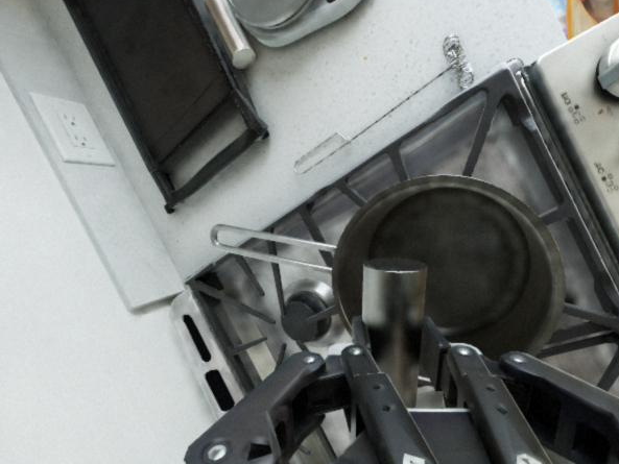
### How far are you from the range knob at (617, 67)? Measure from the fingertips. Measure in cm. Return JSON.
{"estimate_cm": 28.6}

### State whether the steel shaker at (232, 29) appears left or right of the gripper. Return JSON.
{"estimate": "left"}

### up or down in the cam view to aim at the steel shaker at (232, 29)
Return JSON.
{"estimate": "up"}

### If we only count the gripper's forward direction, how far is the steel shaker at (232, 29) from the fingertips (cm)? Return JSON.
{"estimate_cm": 29.6}

